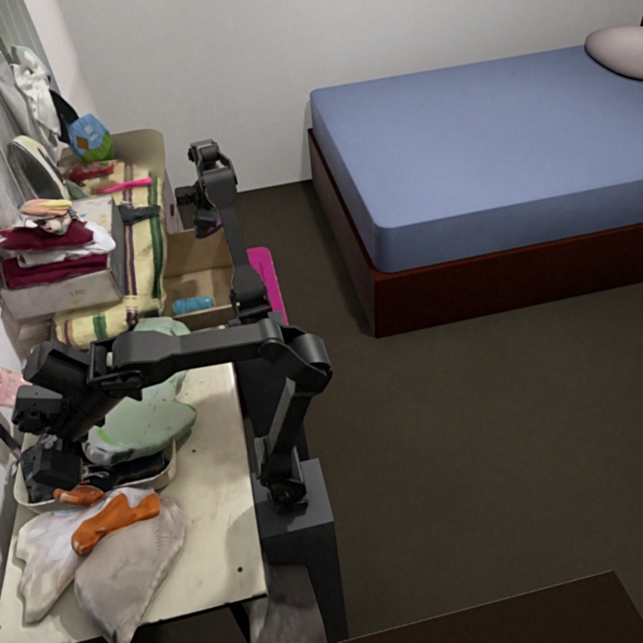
camera-nearest of the clothes iron seen at [37, 159] and point [80, 81] = The clothes iron seen at [37, 159]
the folded white garment seen at [94, 247] camera depth = 1.35 metres
distance camera to the grey-white garment seen at [136, 571] = 1.00 metres
point [65, 309] observed depth = 1.39 metres
point [206, 623] behind point [0, 620] (depth) = 0.67 metres
